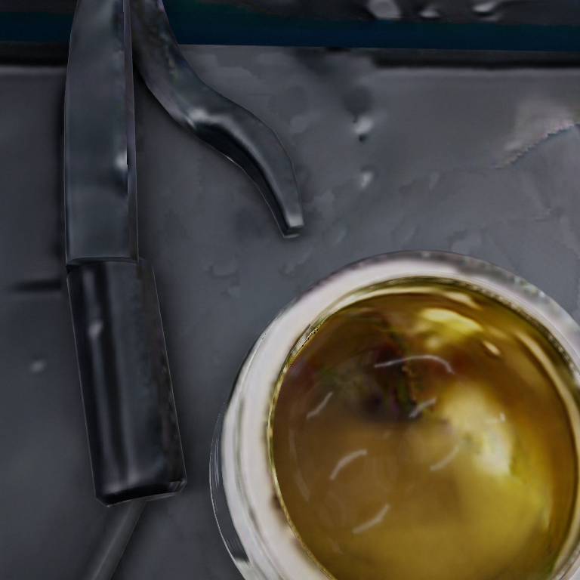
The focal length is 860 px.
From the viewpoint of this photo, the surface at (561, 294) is 319 mm away.
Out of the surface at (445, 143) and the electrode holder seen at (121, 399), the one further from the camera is the surface at (445, 143).
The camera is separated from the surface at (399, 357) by 266 mm.
